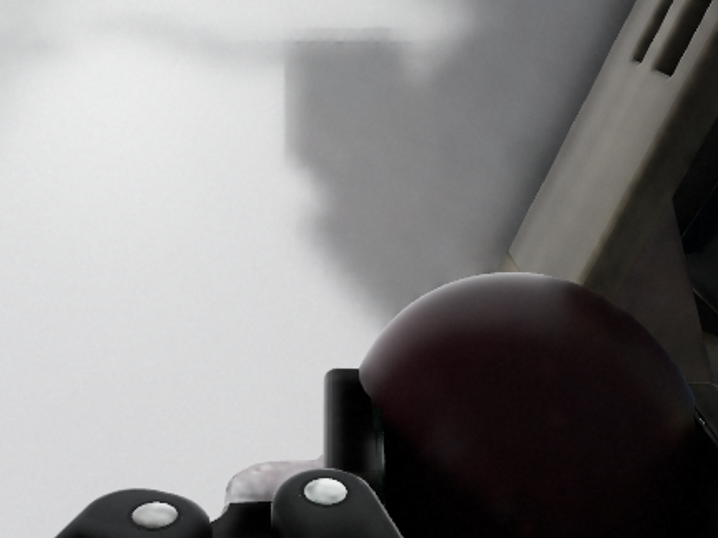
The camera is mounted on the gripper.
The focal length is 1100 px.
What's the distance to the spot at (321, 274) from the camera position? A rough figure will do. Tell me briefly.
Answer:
It's 28 cm away.
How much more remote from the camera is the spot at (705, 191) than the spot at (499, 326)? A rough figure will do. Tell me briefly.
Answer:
The spot at (705, 191) is farther by 13 cm.
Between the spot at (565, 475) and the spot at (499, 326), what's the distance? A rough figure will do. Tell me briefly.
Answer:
Around 2 cm.
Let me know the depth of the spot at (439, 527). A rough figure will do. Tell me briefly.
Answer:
Somewhere near 14 cm.
